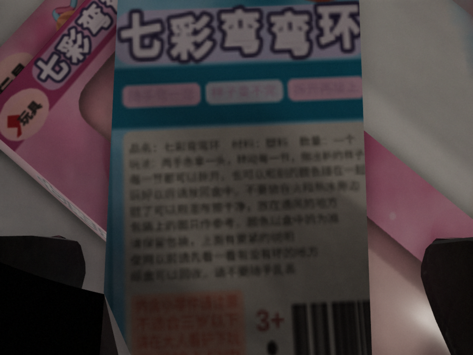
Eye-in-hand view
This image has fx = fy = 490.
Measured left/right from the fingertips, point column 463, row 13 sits 8.3 centimeters to the right.
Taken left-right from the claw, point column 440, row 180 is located 7.0 centimeters to the right.
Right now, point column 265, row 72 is 4.3 centimeters from the gripper tips.
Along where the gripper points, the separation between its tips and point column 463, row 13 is 9.8 centimeters.
